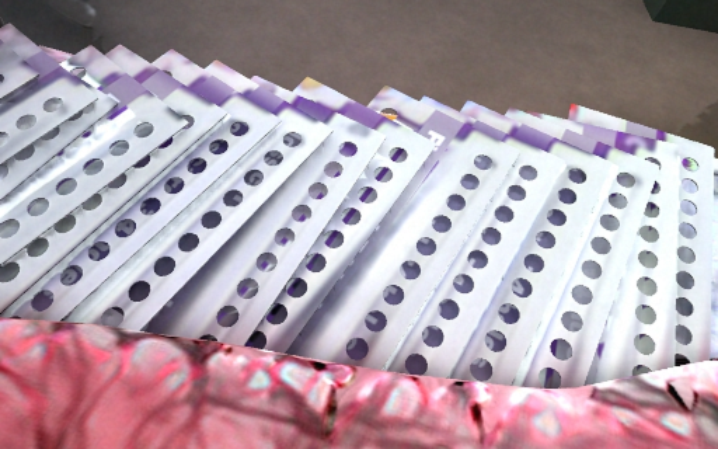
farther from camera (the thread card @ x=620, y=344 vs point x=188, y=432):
the thread card @ x=620, y=344
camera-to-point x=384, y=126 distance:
242 mm
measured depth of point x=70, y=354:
173 mm
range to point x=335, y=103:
249 mm
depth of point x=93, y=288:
191 mm
